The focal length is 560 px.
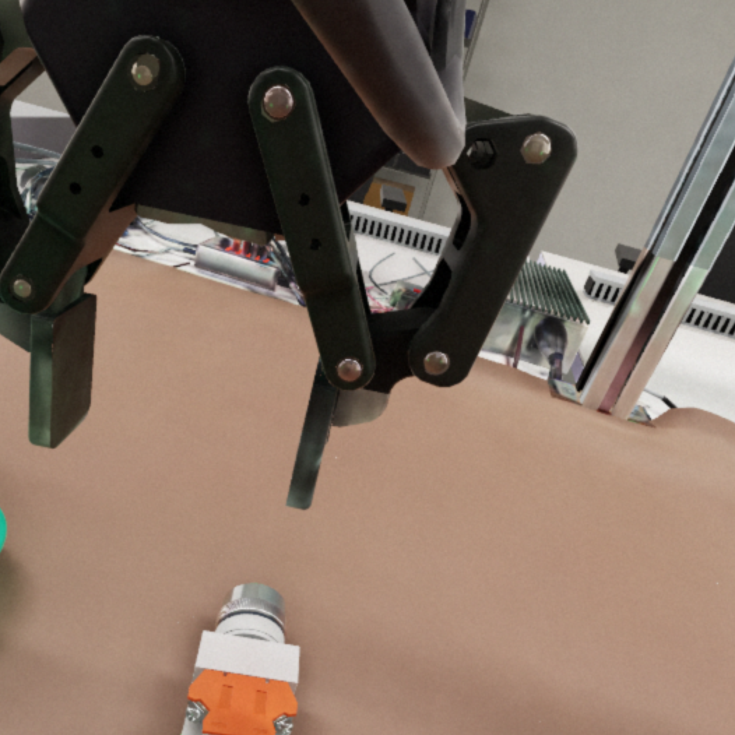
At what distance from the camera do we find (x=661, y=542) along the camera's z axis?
385 mm

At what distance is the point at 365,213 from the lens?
91.8 cm

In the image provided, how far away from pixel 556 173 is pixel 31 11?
0.106m

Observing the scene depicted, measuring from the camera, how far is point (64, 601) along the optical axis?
0.752 feet

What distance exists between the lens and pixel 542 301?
608mm

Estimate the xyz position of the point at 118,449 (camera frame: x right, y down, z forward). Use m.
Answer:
(-0.148, 0.048, 0.319)

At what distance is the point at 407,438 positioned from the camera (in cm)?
41.4

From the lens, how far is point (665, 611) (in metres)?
0.329

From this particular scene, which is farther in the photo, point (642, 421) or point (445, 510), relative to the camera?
point (642, 421)

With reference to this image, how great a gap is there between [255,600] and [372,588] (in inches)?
3.08

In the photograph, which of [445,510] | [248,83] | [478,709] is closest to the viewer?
[248,83]

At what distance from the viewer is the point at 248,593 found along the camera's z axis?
0.227m

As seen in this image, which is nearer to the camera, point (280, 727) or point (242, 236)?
point (242, 236)

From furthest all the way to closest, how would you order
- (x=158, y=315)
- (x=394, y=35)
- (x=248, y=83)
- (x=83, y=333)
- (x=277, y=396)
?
(x=158, y=315), (x=277, y=396), (x=83, y=333), (x=248, y=83), (x=394, y=35)

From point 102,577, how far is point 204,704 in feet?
0.298

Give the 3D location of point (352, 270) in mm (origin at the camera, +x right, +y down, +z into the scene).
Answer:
(-3, -20, 116)

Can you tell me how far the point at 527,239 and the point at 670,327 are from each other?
0.415 meters

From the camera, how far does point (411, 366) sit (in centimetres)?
12.7

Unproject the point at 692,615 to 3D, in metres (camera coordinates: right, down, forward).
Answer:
(0.176, 0.135, 0.332)

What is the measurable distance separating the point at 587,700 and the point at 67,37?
1.010 feet

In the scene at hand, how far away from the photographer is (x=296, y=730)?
214mm

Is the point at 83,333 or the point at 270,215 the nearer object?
the point at 270,215

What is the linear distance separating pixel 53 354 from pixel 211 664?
12.7 centimetres
